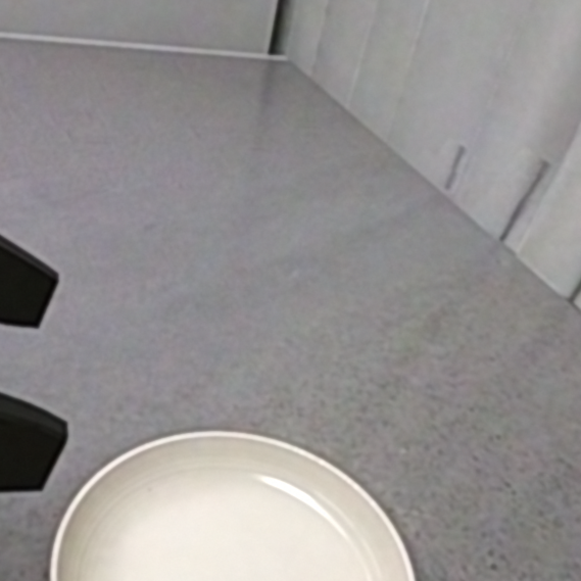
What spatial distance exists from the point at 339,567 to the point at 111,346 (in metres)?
0.25

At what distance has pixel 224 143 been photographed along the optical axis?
2.957 feet

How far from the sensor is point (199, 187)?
78.3 centimetres

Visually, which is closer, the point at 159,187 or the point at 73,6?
the point at 159,187

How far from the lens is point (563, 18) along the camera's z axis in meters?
0.77

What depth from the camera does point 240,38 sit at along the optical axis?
1.24 meters

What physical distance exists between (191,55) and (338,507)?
920mm

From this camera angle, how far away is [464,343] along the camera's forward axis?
2.083 ft

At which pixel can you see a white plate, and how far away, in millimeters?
(170, 549), 371 millimeters

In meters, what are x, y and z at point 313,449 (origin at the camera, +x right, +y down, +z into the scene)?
(0.016, 0.115, 0.473)

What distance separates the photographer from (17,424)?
156mm

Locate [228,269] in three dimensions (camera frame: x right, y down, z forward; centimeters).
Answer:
(-6.0, -1.6, 65.3)

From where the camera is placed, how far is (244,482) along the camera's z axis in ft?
1.40

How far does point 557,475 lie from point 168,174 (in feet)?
1.70

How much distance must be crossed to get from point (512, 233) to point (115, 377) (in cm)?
53.1

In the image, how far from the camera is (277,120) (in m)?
1.01

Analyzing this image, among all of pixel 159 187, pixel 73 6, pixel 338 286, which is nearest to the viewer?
pixel 338 286
